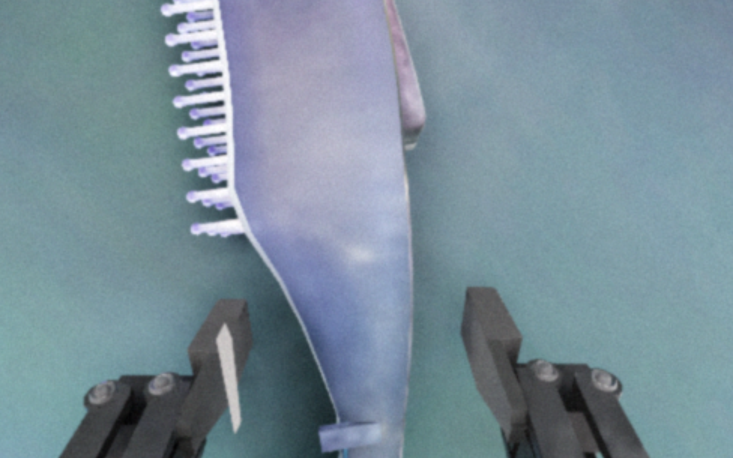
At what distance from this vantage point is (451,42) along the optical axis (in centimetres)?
13.9

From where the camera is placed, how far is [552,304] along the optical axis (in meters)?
0.140

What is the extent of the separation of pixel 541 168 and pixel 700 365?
93mm

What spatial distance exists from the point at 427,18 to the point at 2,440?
0.176 metres

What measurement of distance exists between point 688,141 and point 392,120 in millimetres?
130

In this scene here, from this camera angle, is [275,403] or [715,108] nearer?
[275,403]

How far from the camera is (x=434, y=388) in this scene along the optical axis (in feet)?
0.434

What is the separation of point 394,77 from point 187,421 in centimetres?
7.9

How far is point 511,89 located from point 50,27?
0.467ft

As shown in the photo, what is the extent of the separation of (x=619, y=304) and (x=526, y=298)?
36 millimetres

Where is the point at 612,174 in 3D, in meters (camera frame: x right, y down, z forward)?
(0.088, -0.019, 0.147)

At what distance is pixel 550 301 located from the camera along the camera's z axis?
0.460 ft

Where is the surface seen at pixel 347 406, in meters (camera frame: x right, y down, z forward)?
(-0.004, 0.038, 0.089)

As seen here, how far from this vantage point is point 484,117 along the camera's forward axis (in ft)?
0.458

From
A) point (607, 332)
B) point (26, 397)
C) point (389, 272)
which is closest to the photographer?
point (389, 272)

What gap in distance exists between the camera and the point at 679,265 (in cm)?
15.0

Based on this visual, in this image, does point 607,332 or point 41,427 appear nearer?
point 41,427

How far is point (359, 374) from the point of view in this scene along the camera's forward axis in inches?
3.48

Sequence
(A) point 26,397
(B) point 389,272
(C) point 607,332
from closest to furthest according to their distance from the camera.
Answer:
(B) point 389,272 < (A) point 26,397 < (C) point 607,332

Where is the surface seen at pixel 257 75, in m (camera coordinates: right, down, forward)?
(-0.025, -0.035, 0.094)

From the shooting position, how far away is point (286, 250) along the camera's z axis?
0.297 feet

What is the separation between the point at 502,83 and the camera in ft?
0.464
